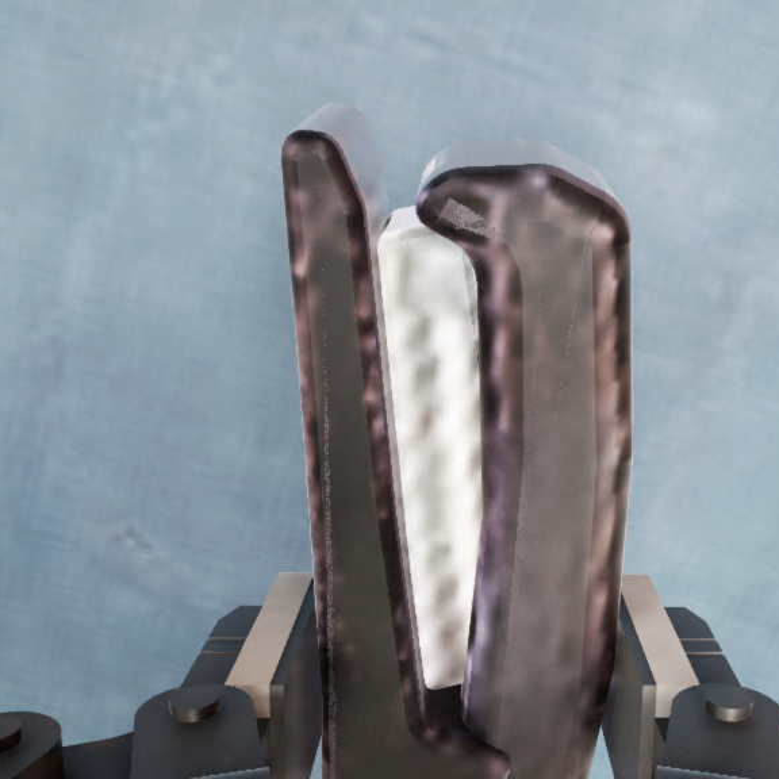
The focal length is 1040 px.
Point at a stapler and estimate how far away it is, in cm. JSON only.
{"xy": [421, 365], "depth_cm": 12.6}
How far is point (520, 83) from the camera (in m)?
0.183
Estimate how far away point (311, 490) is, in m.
0.123
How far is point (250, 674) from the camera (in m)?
0.120
